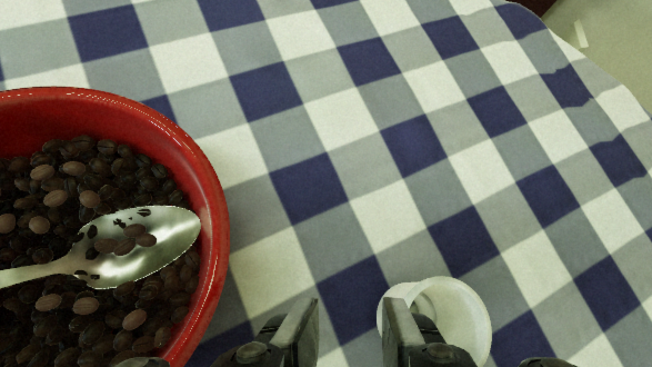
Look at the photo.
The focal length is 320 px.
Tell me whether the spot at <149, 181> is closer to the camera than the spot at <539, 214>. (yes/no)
Yes
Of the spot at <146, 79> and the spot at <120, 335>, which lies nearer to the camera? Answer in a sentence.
Of the two, the spot at <146, 79> and the spot at <120, 335>, the one nearest the camera is the spot at <120, 335>.
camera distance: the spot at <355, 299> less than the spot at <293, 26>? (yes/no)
Yes
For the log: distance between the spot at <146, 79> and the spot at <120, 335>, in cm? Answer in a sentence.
The Euclidean distance from the spot at <146, 79> to the spot at <120, 335> measures 16.6 centimeters.
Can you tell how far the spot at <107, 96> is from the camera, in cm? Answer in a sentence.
The camera sees the spot at <107, 96> at a depth of 17.1 centimeters.
